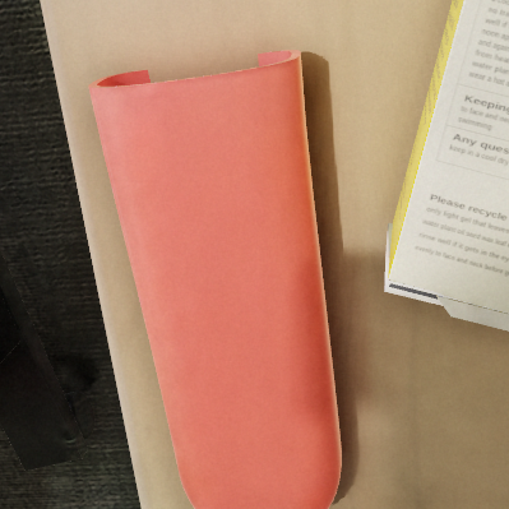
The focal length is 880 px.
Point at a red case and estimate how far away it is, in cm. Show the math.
Position in the image: (257, 295)
Edges: (139, 296), (322, 277)
Apparent span = sqrt((322 - 139)**2 + (296 - 277)**2) = 184 px
Physical span ~ 3.8 cm
Distance from the camera = focal length * physical span / apparent span = 880 * 3.8 / 184 = 18.2 cm
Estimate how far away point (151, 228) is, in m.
0.174
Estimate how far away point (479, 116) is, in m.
0.144
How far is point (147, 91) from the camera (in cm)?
16.4
